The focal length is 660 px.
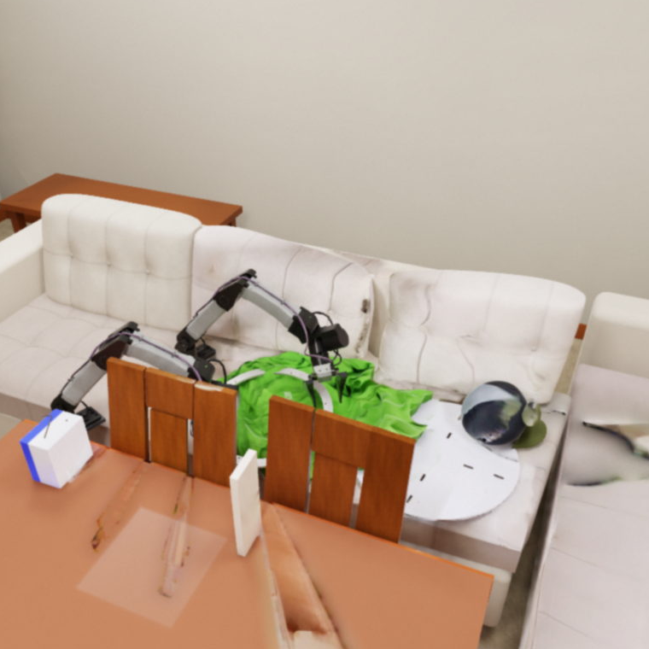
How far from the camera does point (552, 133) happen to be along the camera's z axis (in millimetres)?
2757

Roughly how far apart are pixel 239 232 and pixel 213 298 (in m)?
0.375

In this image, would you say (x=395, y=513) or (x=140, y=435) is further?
(x=140, y=435)

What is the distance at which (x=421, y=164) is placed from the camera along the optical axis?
3.035 meters

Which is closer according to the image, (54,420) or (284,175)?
(54,420)

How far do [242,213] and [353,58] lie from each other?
40.28 inches

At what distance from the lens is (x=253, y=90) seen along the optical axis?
124.30 inches

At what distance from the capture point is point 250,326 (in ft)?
7.381

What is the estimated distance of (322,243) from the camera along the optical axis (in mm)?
3459

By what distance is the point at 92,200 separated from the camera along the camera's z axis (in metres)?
2.495

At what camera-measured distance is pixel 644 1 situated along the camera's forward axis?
241.0cm

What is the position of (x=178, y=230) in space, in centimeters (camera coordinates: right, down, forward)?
(-50.8, -32.6, 230.1)

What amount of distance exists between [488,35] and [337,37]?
643 mm

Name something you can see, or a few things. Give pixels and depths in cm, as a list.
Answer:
- dining chair (336, 458): 140.7 cm
- white upright board (246, 533): 133.5 cm
- cushion (520, 349): 198.3 cm

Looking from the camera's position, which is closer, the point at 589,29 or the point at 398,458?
the point at 398,458

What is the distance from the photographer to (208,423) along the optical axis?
1.478 metres

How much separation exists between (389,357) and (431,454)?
1.247ft

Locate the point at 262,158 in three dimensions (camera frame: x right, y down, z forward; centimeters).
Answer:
(-31.2, -83.4, 332.8)
